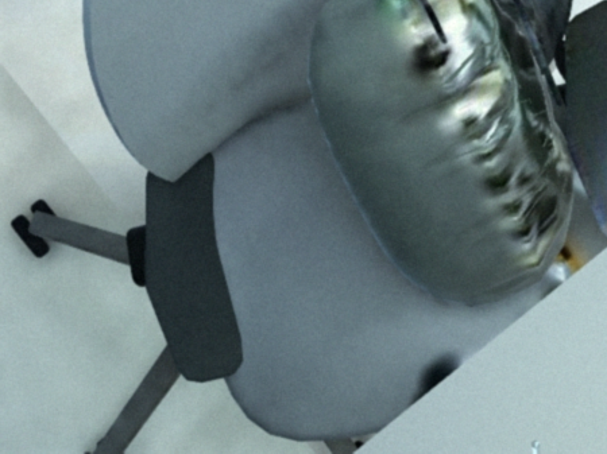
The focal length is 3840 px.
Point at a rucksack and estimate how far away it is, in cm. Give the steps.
Pixel: (467, 86)
Opposite edges: (340, 171), (555, 84)
Size in pixels = √((555 − 340)² + (171 − 84)²) = 232 px
Actual size ≈ 27.3 cm
Distance from the camera = focal length × actual size ÷ size in pixels = 3840 × 27.3 ÷ 232 = 451.9 cm
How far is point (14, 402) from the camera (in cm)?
495.9
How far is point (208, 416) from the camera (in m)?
4.949
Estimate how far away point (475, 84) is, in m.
4.200
